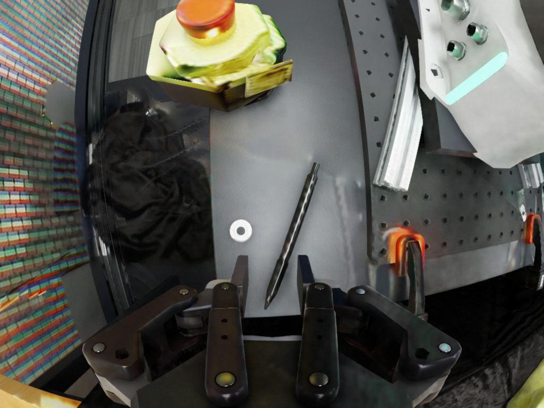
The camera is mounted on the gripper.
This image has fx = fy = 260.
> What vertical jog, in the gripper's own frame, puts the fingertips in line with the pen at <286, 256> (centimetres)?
It's 2.1 cm down in the gripper's frame.
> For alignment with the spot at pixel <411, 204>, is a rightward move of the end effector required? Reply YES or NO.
YES
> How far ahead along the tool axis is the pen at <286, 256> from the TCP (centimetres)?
Approx. 6.4 cm.
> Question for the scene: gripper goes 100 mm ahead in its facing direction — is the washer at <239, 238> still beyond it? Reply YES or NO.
NO
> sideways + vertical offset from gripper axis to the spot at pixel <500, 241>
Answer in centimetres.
It's 28.2 cm to the right and 2.2 cm down.
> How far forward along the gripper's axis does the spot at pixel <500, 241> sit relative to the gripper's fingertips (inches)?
2.7 in more.
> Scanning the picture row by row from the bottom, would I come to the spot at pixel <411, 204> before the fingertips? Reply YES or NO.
NO.
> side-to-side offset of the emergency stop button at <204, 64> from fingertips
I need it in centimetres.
4.8 cm to the left or so.
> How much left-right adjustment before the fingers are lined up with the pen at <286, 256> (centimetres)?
1.2 cm to the right.
